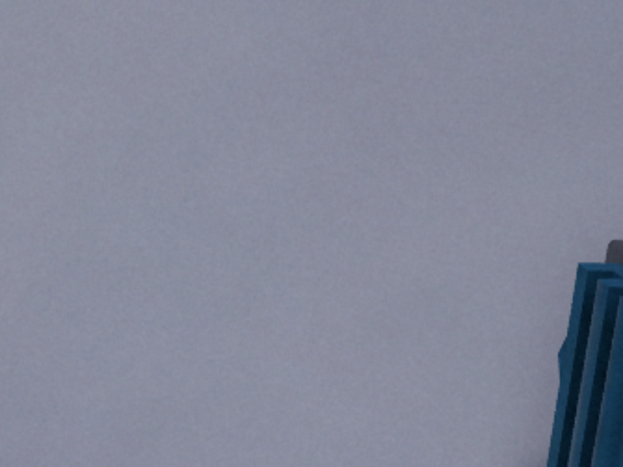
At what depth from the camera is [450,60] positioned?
14.3 centimetres

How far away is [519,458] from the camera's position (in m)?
0.129

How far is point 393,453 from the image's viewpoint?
131 millimetres

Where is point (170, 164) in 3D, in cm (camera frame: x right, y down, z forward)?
(-2.0, -0.9, 14.4)

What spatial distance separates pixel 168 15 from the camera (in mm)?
149

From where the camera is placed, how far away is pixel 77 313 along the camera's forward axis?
140 mm

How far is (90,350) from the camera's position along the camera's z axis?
138mm

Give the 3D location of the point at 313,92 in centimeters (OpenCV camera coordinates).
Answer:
(0.0, -1.9, 14.4)

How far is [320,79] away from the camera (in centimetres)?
14.5

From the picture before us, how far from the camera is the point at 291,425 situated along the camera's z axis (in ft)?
0.437

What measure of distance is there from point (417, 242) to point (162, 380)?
0.038 metres

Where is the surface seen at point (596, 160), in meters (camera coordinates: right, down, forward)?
(0.036, -0.009, 0.138)

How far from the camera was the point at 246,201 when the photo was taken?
141mm
